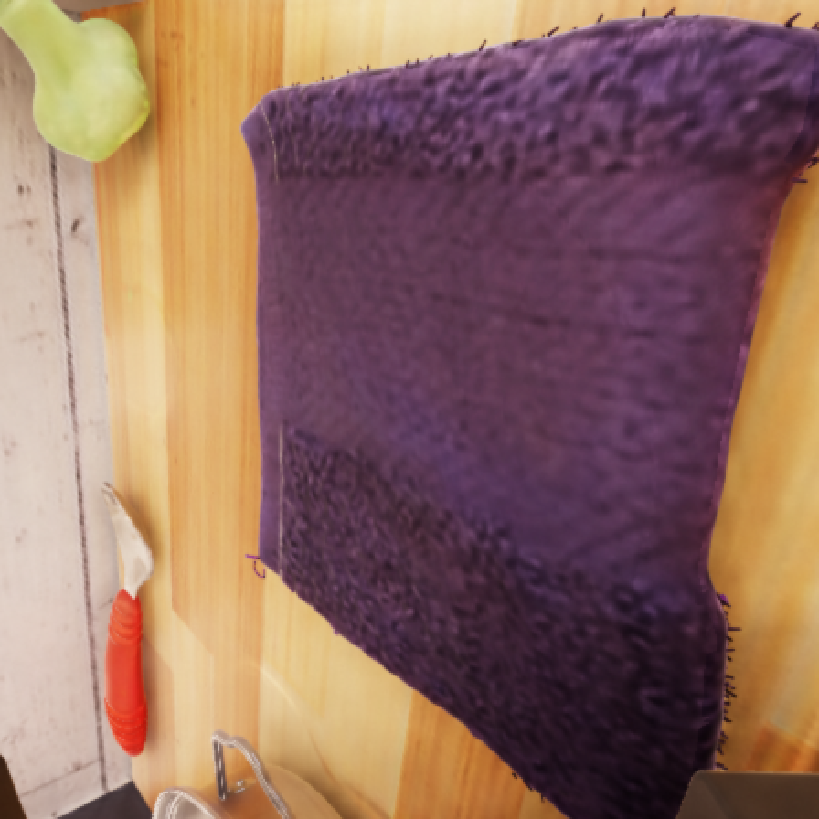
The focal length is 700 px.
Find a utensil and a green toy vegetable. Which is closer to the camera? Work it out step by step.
Utensil: pixel (121, 635), depth: about 27.0 cm
Green toy vegetable: pixel (90, 79), depth: about 17.5 cm
Compare the depths: 17.5 < 27.0
Answer: green toy vegetable
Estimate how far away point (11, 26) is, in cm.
16.5
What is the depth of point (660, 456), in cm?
7.9
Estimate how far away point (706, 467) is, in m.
0.075
